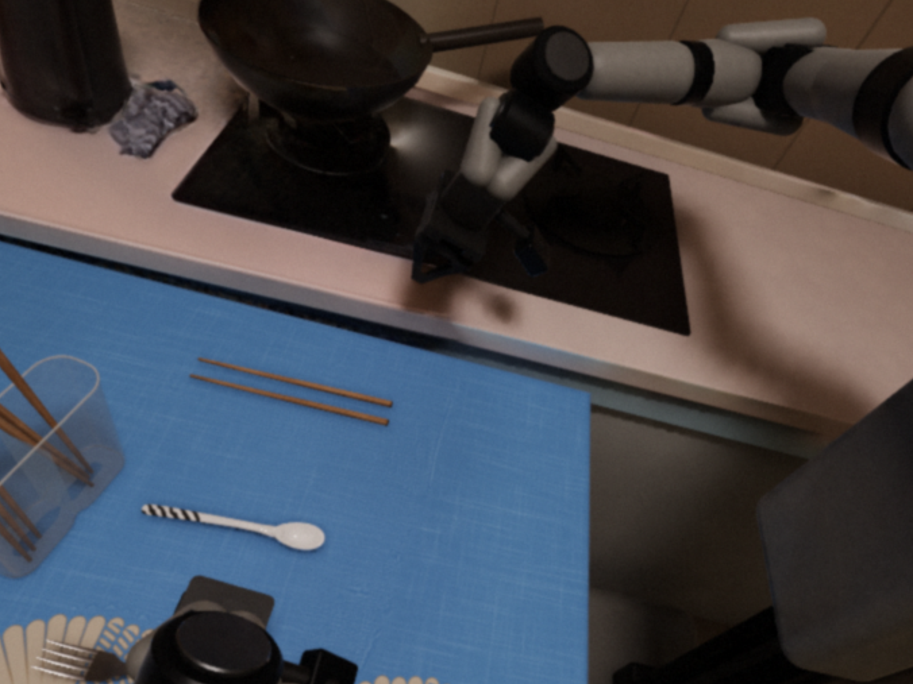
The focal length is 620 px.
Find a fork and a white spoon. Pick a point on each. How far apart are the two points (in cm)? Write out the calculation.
Fork: pixel (100, 663), depth: about 50.8 cm
White spoon: pixel (284, 532), depth: about 62.3 cm
Difference in the image plane: about 13.1 cm
Depth difference = 62.3 - 50.8 = 11.5 cm
Total distance = sqrt(difference in the image plane^2 + depth difference^2) = sqrt(13.1^2 + 11.5^2) = 17.4 cm
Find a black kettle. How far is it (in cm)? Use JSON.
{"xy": [72, 37], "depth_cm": 77.1}
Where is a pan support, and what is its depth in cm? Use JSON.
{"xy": [611, 230], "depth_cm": 99.8}
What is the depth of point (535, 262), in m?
0.67
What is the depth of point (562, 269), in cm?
91.9
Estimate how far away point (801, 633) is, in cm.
54.3
